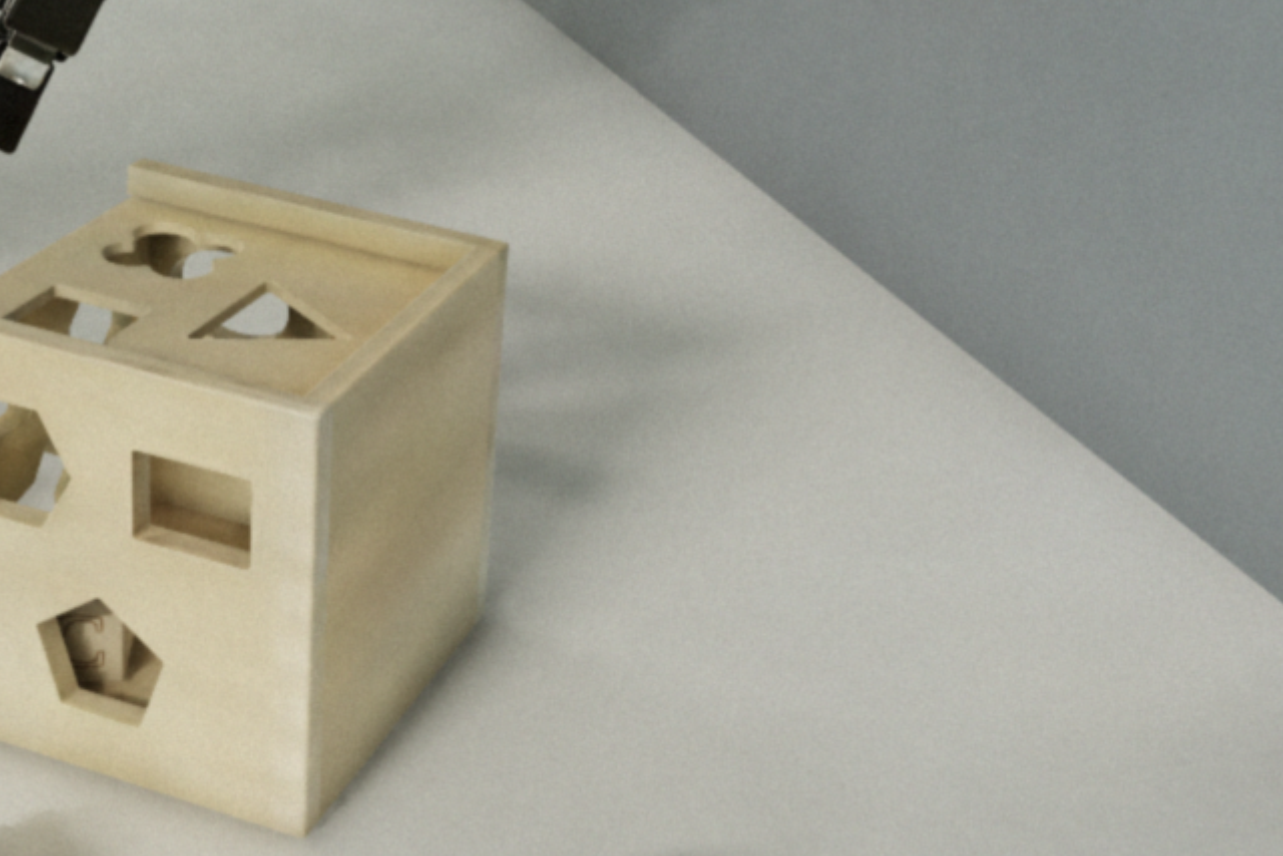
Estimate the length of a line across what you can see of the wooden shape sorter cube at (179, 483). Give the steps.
True span ≈ 19.9 cm
Edge pixels: (112, 777), (250, 182)
Apparent span = sqrt((250 - 112)^2 + (777 - 182)^2) = 611 px
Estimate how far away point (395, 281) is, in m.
0.71
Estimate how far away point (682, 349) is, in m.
0.98
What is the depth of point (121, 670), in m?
0.69
